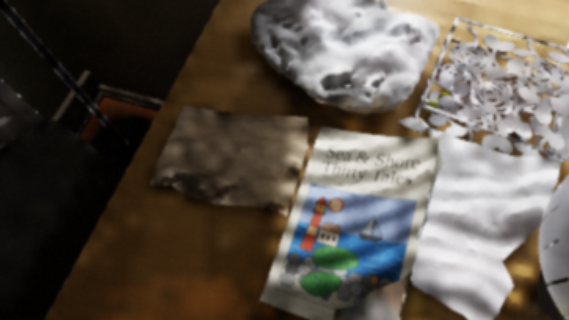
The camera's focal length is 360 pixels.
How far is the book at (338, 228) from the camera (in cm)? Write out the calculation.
Physical span ≈ 12.2 cm
Endpoints: (290, 217), (418, 247)
Span in pixels = √((418 − 290)² + (247 − 217)²) = 131 px
Distance from the camera = focal length × physical span / span in pixels = 360 × 12.2 / 131 = 33.5 cm
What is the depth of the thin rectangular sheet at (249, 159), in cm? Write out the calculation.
Physical span ≈ 16.1 cm
Endpoints: (164, 146), (301, 167)
Span in pixels = √((301 − 164)² + (167 − 146)²) = 139 px
Distance from the camera = focal length × physical span / span in pixels = 360 × 16.1 / 139 = 41.7 cm
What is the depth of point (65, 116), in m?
1.221
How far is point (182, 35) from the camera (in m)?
0.948
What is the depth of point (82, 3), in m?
0.962
